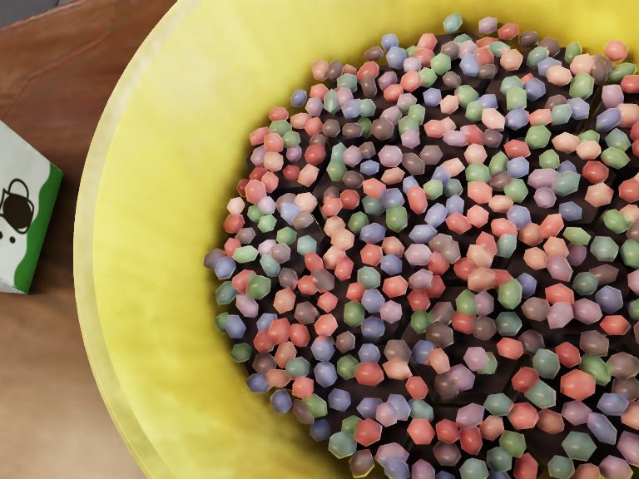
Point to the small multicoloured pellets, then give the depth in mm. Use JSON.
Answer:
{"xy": [287, 342], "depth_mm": 145}

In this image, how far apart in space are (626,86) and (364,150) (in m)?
0.069

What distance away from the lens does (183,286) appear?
0.149 metres

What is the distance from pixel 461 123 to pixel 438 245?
40 millimetres

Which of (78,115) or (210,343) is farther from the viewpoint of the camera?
(78,115)

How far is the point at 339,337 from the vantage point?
142 mm

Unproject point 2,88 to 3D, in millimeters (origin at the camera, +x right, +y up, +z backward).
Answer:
(-141, 67, -244)

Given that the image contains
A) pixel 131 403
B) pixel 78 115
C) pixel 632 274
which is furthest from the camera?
pixel 78 115

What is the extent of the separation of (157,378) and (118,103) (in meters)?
0.069

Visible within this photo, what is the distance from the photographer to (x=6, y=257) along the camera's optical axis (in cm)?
18.9

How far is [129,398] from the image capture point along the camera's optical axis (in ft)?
0.375

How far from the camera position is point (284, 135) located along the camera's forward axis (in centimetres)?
16.8

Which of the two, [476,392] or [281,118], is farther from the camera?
[281,118]

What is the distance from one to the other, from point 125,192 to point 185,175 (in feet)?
0.071

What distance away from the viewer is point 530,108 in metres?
0.161

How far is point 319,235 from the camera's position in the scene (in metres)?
0.157

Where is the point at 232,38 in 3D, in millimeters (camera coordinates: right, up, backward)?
(-25, 57, -160)

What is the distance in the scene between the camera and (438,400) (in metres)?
0.154
